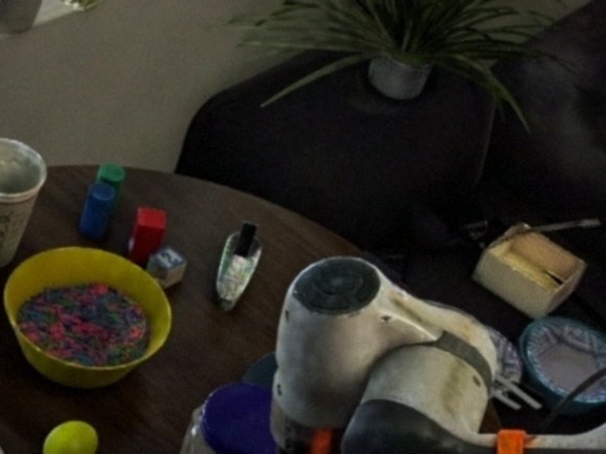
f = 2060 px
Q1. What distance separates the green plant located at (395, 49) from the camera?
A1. I'd estimate 3.36 m.

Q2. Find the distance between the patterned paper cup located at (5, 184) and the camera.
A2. Close to 2.24 m.

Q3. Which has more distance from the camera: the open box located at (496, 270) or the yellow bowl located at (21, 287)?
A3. It would be the open box.

